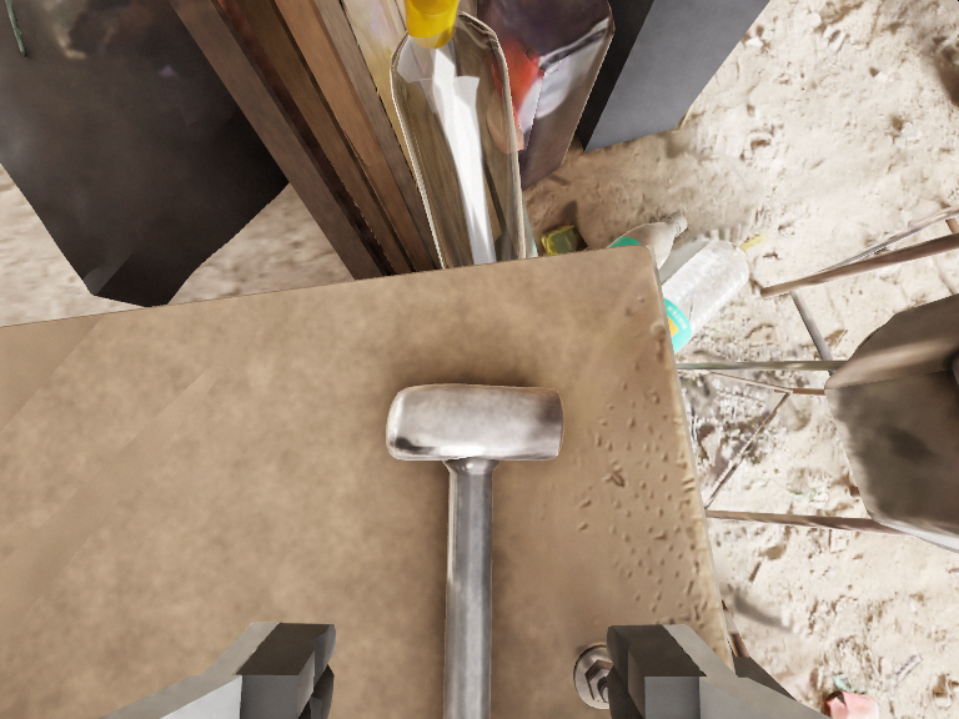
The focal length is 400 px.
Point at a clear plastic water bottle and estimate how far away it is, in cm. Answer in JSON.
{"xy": [693, 302], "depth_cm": 49.4}
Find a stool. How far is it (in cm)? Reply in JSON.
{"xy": [849, 270], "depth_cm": 44.3}
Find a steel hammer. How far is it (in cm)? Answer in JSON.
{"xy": [431, 411], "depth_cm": 17.6}
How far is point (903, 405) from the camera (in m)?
0.218
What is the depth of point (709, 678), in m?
0.061
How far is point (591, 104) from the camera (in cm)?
52.9
